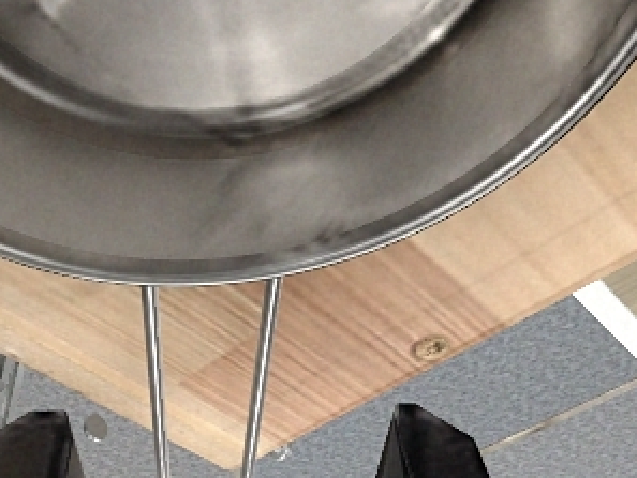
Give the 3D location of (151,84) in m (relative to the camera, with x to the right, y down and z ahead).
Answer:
(-0.025, -0.023, 0.115)

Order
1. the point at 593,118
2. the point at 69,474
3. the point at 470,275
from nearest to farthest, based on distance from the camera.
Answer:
the point at 69,474 → the point at 593,118 → the point at 470,275

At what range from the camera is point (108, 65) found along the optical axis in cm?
11.2

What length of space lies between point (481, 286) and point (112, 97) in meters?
0.080

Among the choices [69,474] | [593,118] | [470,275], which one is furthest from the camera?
[470,275]

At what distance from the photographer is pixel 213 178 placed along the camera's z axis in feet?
0.382

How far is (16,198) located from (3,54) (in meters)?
0.023

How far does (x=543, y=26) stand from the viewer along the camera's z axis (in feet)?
0.328

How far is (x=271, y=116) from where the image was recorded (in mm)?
121

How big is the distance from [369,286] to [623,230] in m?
0.046

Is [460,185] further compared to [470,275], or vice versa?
[470,275]

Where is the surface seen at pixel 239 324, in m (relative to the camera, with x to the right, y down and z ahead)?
(-0.016, 0.017, 0.156)

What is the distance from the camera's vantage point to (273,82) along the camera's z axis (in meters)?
0.117

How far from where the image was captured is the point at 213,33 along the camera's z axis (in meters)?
0.111

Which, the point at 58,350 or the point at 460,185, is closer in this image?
the point at 460,185

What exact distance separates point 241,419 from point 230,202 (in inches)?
3.18

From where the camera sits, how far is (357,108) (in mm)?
119

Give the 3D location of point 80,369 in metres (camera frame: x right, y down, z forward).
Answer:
(-0.051, 0.028, 0.161)

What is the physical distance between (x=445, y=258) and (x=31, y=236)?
79 millimetres

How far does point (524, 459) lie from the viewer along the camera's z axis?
4.496 ft

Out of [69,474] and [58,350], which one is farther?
[58,350]

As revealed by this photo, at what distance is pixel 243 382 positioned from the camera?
0.169m
